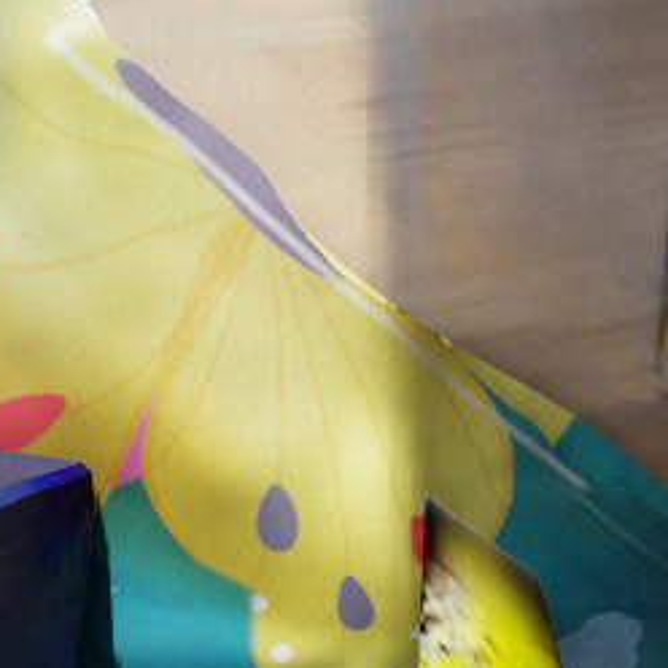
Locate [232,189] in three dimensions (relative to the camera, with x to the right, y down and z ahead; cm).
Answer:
(-2.9, -4.6, 20.8)

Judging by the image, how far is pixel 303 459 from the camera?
0.200 meters

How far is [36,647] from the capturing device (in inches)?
7.60

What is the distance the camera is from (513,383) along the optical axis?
8.68 inches

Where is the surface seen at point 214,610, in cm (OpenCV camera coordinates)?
(-4.1, 10.5, 22.1)

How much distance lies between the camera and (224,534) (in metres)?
0.208

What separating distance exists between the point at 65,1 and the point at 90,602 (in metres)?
0.197

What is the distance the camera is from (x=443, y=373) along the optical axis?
205 millimetres

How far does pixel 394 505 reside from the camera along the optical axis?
0.200 meters

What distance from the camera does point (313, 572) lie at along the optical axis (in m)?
0.208

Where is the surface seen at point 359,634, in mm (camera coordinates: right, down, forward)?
(12, 117, 215)

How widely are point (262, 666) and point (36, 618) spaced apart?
8.0 cm

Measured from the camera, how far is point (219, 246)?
207mm

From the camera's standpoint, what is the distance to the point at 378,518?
199 millimetres
